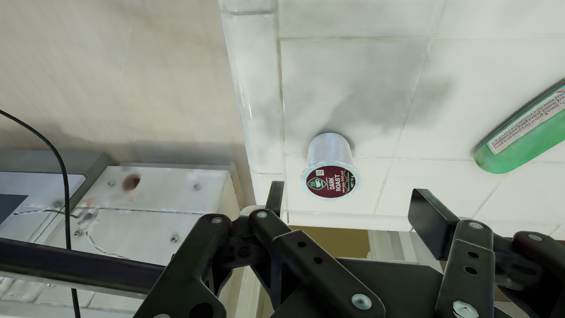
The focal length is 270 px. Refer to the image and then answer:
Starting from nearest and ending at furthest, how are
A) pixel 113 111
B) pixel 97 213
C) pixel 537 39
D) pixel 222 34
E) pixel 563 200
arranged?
pixel 537 39
pixel 563 200
pixel 222 34
pixel 97 213
pixel 113 111

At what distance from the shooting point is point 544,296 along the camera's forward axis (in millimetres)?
103

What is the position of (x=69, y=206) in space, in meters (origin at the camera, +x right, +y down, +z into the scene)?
(-0.243, 0.054, 0.304)

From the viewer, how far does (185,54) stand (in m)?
1.183

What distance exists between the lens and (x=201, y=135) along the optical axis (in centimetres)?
151.1

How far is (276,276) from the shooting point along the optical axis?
0.097 m

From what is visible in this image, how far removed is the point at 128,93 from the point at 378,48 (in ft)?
4.832

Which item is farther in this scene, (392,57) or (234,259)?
(392,57)

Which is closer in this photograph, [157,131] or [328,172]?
[328,172]

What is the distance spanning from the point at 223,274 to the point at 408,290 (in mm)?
71

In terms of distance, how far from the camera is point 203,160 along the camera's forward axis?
1.649 meters

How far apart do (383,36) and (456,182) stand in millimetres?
177

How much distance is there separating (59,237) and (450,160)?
5.364ft

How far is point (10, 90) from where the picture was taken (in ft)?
4.668

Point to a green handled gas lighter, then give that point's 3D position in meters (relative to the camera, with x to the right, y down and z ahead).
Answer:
(529, 126), at (0.184, -0.024, 0.198)

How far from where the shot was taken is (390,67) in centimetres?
19.7

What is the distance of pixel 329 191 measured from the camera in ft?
0.754

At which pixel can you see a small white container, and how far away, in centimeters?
[326, 157], 21.4 centimeters

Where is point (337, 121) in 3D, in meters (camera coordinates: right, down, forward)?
(0.048, -0.033, 0.235)
